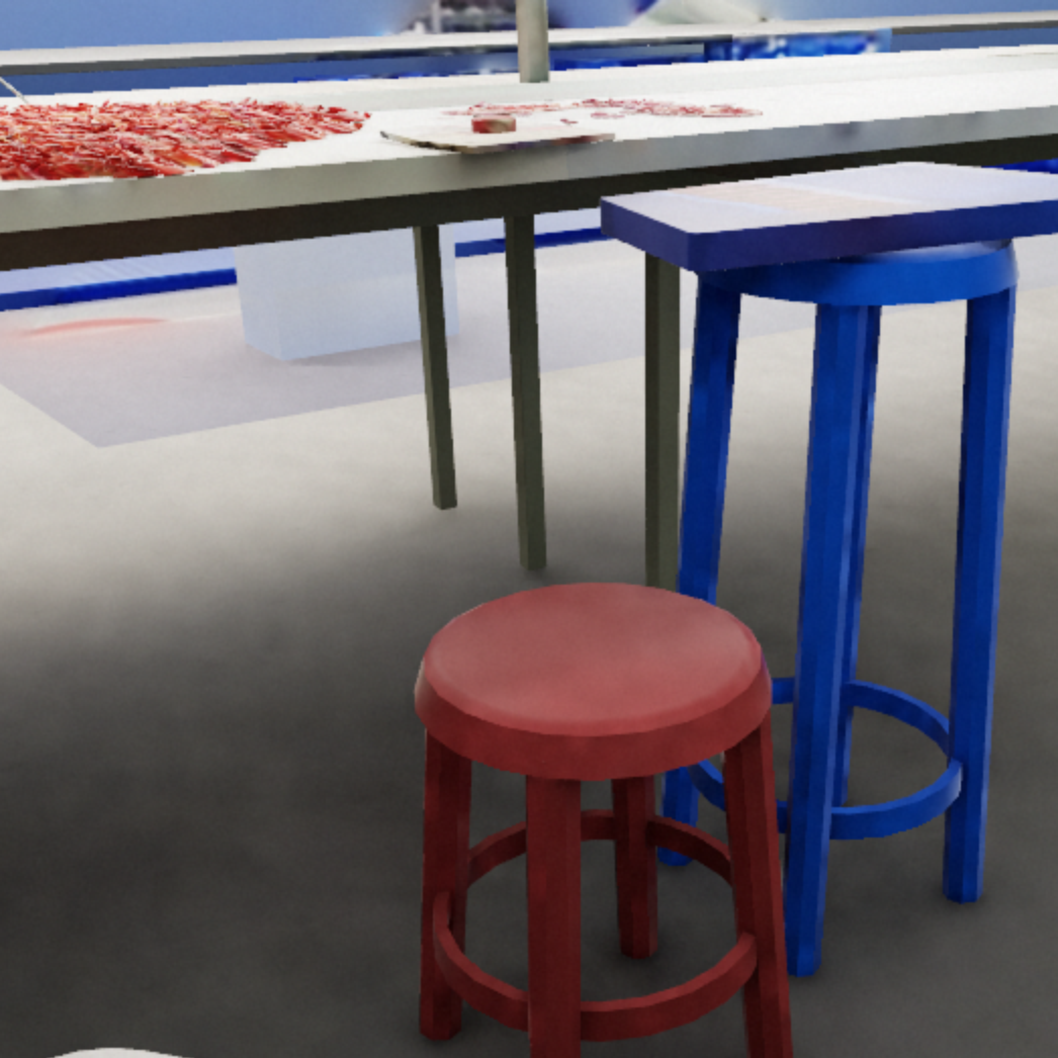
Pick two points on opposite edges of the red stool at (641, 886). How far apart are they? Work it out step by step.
Actual size: about 33.4 cm
Edges: (422, 900), (780, 878)
Size in the image = sqrt((780 - 422)^2 + (900 - 878)^2) = 359 px
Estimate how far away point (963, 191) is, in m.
1.251
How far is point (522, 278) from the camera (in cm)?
217.7
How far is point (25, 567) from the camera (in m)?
2.438
